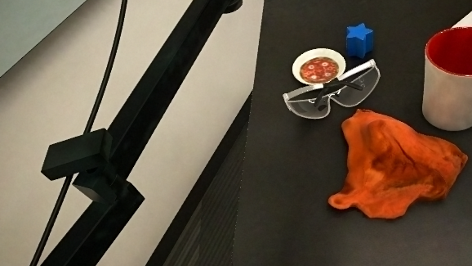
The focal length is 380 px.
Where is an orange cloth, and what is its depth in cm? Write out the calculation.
Location: (434, 164)
Endpoints: (348, 157), (449, 190)
Size in pixels = √((449 - 348)² + (190 - 157)²) = 106 px
Real size ≈ 12.6 cm
Depth = focal length × real size / size in pixels = 380 × 12.6 / 106 = 45.2 cm
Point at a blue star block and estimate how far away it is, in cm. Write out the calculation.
Location: (357, 45)
Endpoints: (359, 24), (359, 57)
Size in pixels = 57 - 24 = 33 px
Real size ≈ 5.3 cm
Depth = focal length × real size / size in pixels = 380 × 5.3 / 33 = 61.0 cm
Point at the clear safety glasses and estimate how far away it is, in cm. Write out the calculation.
Location: (366, 83)
Endpoints: (291, 110), (380, 75)
Size in pixels = √((380 - 291)² + (110 - 75)²) = 96 px
Real size ≈ 14.0 cm
Depth = focal length × real size / size in pixels = 380 × 14.0 / 96 = 55.4 cm
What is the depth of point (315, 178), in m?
0.509
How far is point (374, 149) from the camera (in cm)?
47.8
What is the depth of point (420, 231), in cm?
43.7
